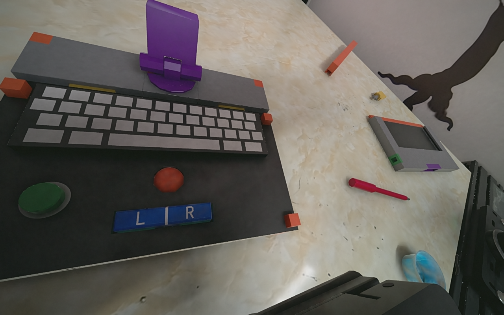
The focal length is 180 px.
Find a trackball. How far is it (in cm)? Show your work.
Location: (165, 179)
Edge pixels: (159, 189), (178, 170)
Size in pixels = sqrt((178 - 159)**2 + (189 - 170)**2) = 27 px
Actual size ~ 2.0 cm
Depth = focal length * actual size / size in pixels = 180 * 2.0 / 27 = 13.3 cm
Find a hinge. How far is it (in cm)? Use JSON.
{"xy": [176, 39], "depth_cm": 15.7}
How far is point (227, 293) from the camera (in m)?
0.152
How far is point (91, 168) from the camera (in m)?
0.123
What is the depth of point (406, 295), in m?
0.046
